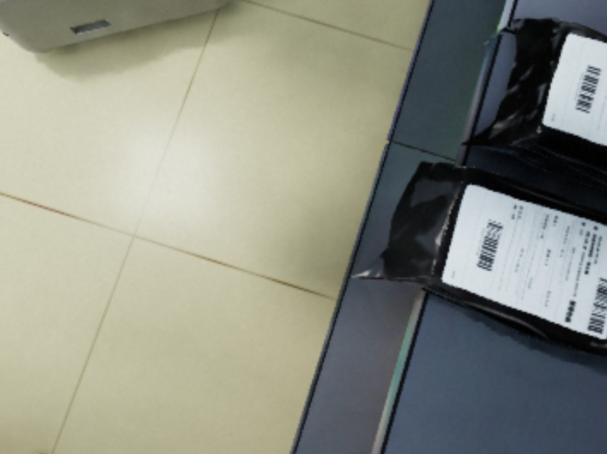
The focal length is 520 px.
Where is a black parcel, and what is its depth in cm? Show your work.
Location: (539, 280)
Opposite edges: (487, 317), (533, 186)
Span in the image = √((533 − 487)² + (317 − 186)²) = 139 px
Physical span ≈ 12.7 cm
Depth = focal length × physical span / span in the image = 520 × 12.7 / 139 = 47.5 cm
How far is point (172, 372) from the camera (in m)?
1.104
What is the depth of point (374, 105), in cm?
119.9
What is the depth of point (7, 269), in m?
1.130
